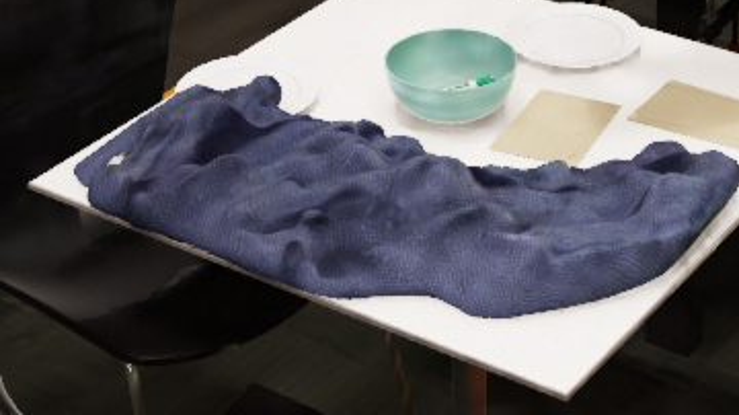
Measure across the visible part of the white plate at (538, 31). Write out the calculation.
True size ≈ 18.8 cm
Opposite edges: (504, 35), (642, 35)
Apparent size = 642 - 504 = 138 px
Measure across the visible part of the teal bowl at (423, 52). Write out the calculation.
True size ≈ 16.2 cm
Opposite edges: (385, 76), (515, 76)
Apparent size = 515 - 385 = 130 px
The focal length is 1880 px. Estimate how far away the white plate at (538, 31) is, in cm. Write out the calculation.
Depth = focal length · true size / apparent size = 1880 · 18.8 / 138 = 256.1 cm
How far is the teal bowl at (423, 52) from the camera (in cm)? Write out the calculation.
Depth = focal length · true size / apparent size = 1880 · 16.2 / 130 = 234.3 cm
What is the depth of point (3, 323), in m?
3.226
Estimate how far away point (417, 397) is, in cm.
304.8
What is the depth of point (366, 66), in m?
2.514
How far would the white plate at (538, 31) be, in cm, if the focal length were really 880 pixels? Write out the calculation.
Depth = focal length · true size / apparent size = 880 · 18.8 / 138 = 119.9 cm
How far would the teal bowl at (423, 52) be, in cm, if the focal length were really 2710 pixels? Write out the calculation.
Depth = focal length · true size / apparent size = 2710 · 16.2 / 130 = 337.7 cm
